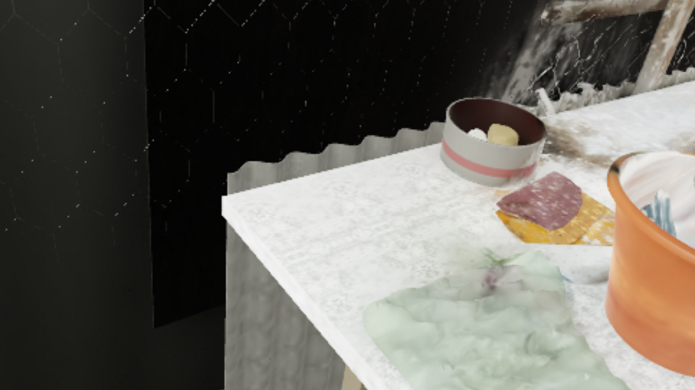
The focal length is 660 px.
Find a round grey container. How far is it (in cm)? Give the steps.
Pixel: (477, 111)
Endpoints: (444, 131), (540, 155)
Size in the image = √((540 − 444)² + (155 − 131)²) = 99 px
Actual size ≈ 16.3 cm
Depth = focal length × actual size ÷ size in the image = 660 × 16.3 ÷ 99 = 108.7 cm
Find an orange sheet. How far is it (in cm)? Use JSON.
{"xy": [583, 230], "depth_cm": 101.5}
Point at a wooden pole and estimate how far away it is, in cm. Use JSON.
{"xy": [669, 25], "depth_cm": 148.0}
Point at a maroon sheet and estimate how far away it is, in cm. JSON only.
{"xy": [540, 207], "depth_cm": 104.4}
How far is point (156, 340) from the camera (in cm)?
151.8
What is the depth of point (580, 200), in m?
1.082
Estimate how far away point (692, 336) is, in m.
0.741
